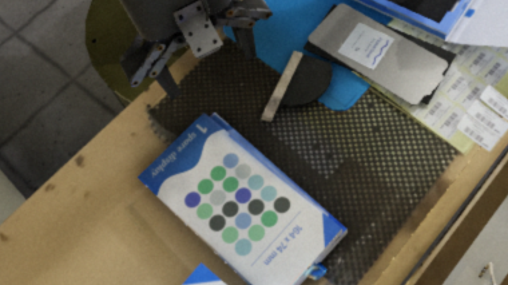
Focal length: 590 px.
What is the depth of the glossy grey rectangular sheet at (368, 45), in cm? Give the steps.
True size ≈ 16.7 cm
Edges: (324, 20), (436, 86)
Size in the image = √((436 - 324)² + (86 - 20)²) = 130 px
Depth = focal length · true size / size in the image = 590 · 16.7 / 130 = 75.8 cm
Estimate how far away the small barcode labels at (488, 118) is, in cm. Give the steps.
True size ≈ 4.3 cm
Edges: (471, 105), (505, 131)
Size in the image = √((505 - 471)² + (131 - 105)²) = 43 px
Depth = focal length · true size / size in the image = 590 · 4.3 / 43 = 59.0 cm
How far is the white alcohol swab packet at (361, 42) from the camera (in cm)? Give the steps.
True size ≈ 5.0 cm
Edges: (348, 36), (383, 54)
Size in the image = √((383 - 348)² + (54 - 36)²) = 39 px
Depth = focal length · true size / size in the image = 590 · 5.0 / 39 = 75.6 cm
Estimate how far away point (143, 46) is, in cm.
57.7
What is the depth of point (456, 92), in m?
0.69
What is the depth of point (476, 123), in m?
0.61
